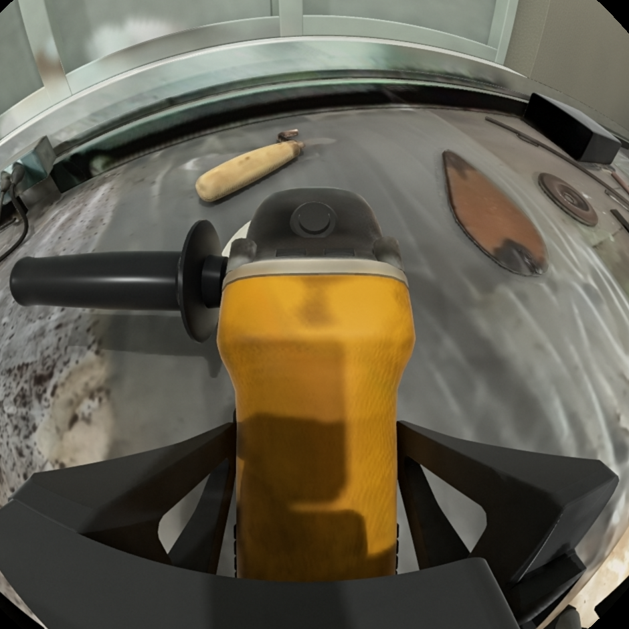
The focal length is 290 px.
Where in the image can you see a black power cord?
[22,212]

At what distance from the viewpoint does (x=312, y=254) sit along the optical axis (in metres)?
0.100

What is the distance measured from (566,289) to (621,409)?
141 millimetres

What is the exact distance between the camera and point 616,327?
208mm

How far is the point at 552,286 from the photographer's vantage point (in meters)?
0.232

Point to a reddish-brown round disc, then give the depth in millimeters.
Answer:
(575, 211), 306 millimeters

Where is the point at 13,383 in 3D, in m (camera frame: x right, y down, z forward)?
(-0.276, 0.066, 0.163)

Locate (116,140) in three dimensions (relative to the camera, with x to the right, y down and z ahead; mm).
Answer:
(-286, -252, 304)

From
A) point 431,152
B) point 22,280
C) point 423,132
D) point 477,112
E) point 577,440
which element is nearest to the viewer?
point 22,280

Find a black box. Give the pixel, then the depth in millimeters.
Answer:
(581, 134), 391 millimeters

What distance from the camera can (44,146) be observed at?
243mm

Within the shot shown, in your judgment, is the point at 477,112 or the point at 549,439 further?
the point at 477,112

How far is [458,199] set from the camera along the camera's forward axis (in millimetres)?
286

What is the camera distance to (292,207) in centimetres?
12.0

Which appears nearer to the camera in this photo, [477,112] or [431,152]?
[431,152]

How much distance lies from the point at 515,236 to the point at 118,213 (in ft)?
1.473

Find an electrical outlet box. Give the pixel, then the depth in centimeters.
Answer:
[41,160], 23.8 centimeters

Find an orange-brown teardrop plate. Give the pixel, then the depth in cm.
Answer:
(512, 230), 26.5 cm

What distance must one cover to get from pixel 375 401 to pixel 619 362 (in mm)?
322

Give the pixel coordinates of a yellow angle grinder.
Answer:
(286,332)

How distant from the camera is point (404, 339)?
0.282 feet

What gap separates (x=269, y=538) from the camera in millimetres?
63

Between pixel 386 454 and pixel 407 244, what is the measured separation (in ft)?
0.685
